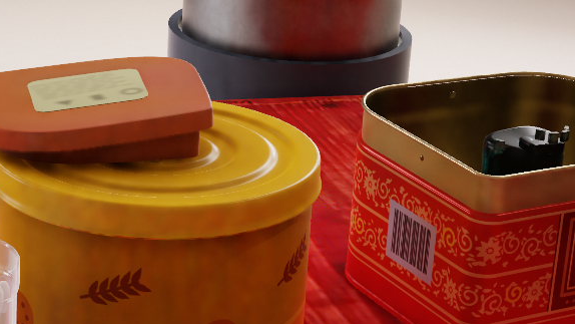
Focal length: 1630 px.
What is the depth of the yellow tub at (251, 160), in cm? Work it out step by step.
Physical size ≈ 13.4 cm
Edges: (16, 209), (318, 149)
Apparent size = √((318 − 16)² + (209 − 149)²) = 308 px
Distance = focal length × physical size ÷ apparent size = 1630 × 13.4 ÷ 308 = 70.9 cm
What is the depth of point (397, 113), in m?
0.827
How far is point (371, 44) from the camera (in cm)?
114.4
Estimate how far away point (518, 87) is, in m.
0.861
